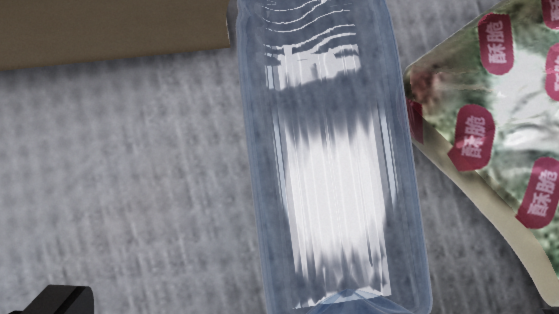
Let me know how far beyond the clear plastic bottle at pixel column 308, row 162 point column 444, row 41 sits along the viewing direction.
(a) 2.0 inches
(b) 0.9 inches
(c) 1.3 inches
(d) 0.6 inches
a
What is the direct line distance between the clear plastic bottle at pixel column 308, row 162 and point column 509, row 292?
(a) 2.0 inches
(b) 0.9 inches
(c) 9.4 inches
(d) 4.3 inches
d
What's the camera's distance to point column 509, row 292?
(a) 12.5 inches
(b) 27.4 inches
a
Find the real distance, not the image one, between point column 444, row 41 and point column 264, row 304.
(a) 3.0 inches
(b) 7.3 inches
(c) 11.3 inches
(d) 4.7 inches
d
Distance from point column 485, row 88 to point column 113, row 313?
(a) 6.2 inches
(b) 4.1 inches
a
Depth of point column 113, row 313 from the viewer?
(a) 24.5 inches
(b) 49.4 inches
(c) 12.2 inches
c
